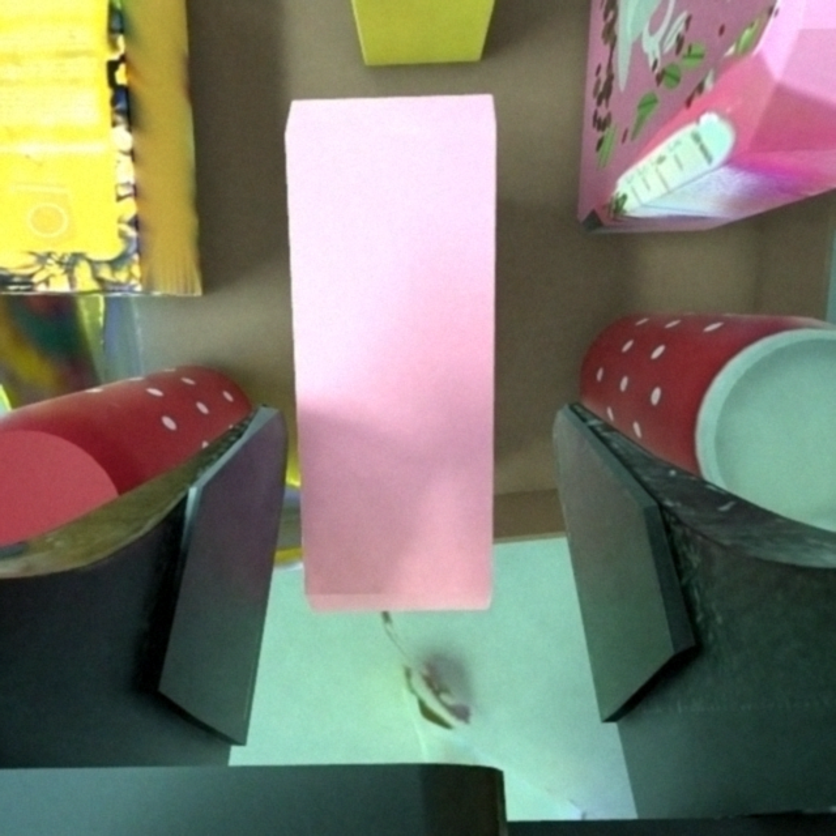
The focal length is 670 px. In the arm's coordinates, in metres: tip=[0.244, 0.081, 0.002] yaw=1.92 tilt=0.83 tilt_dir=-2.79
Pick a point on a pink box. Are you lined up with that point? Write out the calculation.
Pink box: pixel (406, 221)
Where the gripper would land, going straight down: (416, 398)
Gap right in the image ≈ -0.002 m
Gap up in the image ≈ 0.039 m
Image right, in the arm's axes = (cos(yaw), sin(yaw)) = (cos(1.92), sin(1.92)) = (-0.342, 0.940)
Image up, in the arm's axes = (-sin(yaw), cos(yaw)) = (-0.940, -0.342)
Move = gap right × image right + gap up × image up = -0.002 × (-0.342, 0.940) + 0.039 × (-0.940, -0.342) = (-0.036, -0.015) m
New position = tip + move = (0.244, 0.081) + (-0.036, -0.015) = (0.208, 0.066) m
Distance to move = √((-0.036)² + (-0.015)²) = 0.039 m
Lined up (within 0.02 m)? 0.039 ≥ 0.02, so no
